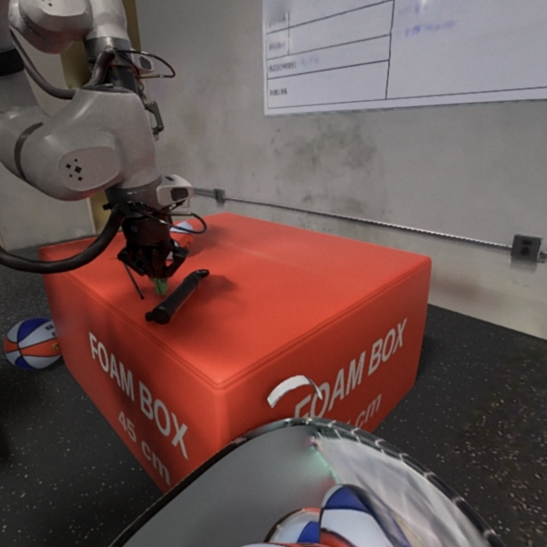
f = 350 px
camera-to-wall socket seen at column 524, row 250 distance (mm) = 1290
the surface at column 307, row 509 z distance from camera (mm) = 522
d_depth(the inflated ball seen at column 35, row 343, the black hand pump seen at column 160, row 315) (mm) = 529
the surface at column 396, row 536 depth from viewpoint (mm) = 395
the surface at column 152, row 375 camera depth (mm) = 649
